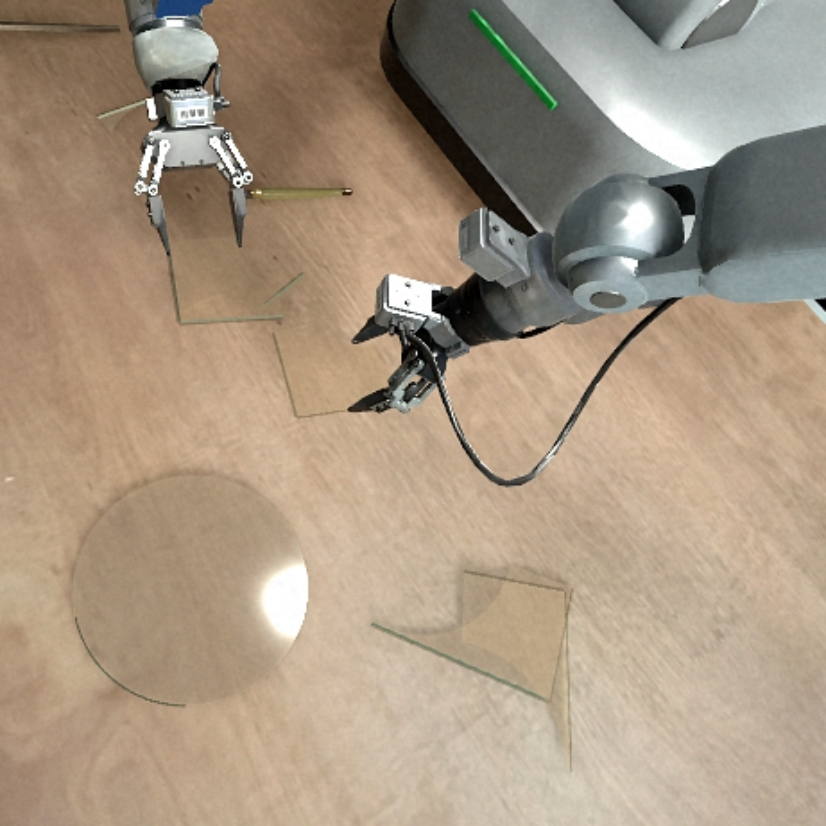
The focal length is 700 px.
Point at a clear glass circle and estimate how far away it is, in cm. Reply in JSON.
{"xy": [180, 590], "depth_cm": 67.6}
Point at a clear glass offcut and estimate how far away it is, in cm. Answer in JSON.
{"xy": [206, 271], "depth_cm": 74.3}
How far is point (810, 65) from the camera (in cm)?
80.0
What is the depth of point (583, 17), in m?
0.760
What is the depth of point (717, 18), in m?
0.744
